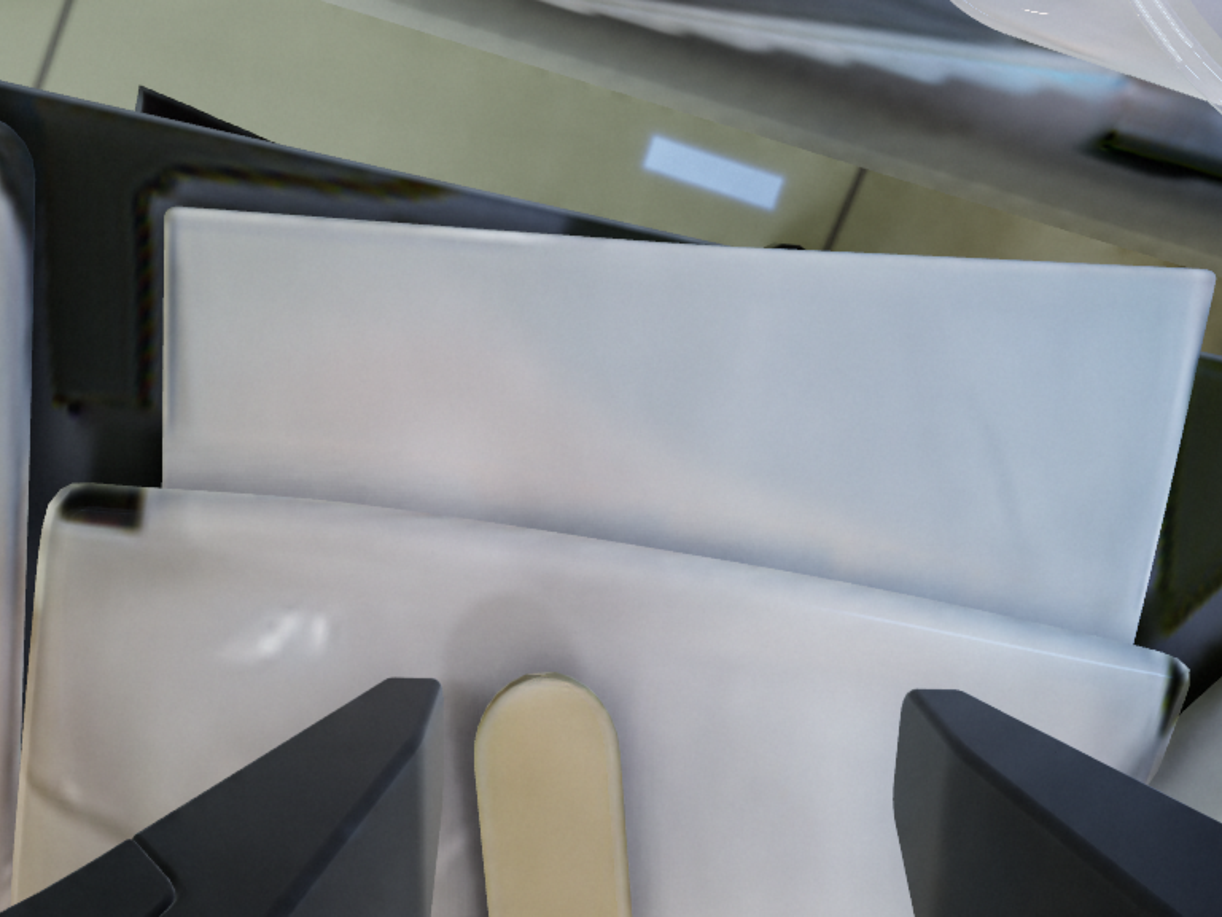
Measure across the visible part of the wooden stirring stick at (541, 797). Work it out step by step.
Physical size ≈ 1.4 cm
Opposite edges: (477, 802), (623, 791)
Size in the image = √((623 - 477)² + (802 - 791)²) = 146 px
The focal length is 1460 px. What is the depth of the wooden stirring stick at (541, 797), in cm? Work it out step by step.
Depth = focal length · physical size / size in the image = 1460 · 1.4 / 146 = 14.0 cm
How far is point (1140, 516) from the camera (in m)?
0.16
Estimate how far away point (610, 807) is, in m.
0.14
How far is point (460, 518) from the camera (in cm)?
14.8
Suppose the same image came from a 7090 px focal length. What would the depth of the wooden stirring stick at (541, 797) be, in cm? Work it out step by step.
Depth = focal length · physical size / size in the image = 7090 · 1.4 / 146 = 68.0 cm
